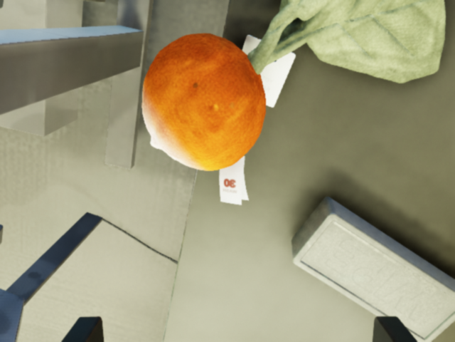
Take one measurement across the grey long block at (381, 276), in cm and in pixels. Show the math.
Physical size ≈ 12.9 cm
Opposite edges: (302, 224), (452, 322)
Size in pixels = √((452 - 302)² + (322 - 224)²) = 179 px
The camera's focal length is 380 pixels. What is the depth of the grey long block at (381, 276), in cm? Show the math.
Depth = focal length · physical size / size in pixels = 380 · 12.9 / 179 = 27.4 cm
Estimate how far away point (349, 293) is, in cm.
28.2
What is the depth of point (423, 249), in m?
0.296
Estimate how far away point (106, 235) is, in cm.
121.6
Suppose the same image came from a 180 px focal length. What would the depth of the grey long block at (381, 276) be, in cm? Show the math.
Depth = focal length · physical size / size in pixels = 180 · 12.9 / 179 = 13.0 cm
